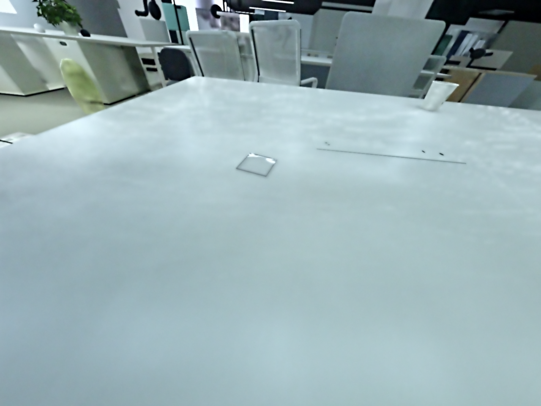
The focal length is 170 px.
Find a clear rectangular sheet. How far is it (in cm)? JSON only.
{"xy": [257, 167], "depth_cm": 25.0}
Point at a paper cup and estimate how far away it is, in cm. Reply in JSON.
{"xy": [441, 90], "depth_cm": 56.1}
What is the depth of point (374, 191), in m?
0.232
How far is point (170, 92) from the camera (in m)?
0.531
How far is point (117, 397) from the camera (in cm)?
8.7
